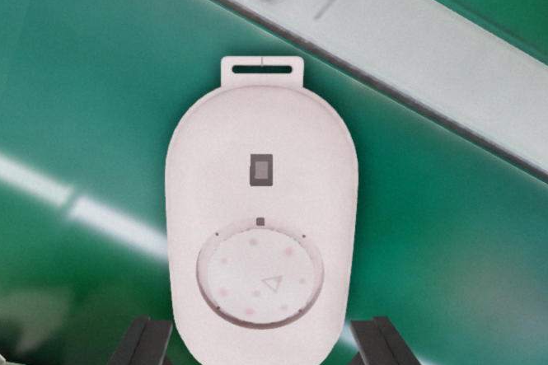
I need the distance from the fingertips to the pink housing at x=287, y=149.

69mm away.

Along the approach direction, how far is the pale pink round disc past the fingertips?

About 33mm, forward only.

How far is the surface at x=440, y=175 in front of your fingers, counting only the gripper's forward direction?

63mm forward.

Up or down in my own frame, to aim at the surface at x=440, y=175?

Up, in the image.

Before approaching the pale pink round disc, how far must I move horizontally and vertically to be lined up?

Slide 5mm to the left and 2mm up.

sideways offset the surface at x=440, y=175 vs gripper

That's 99mm to the right.

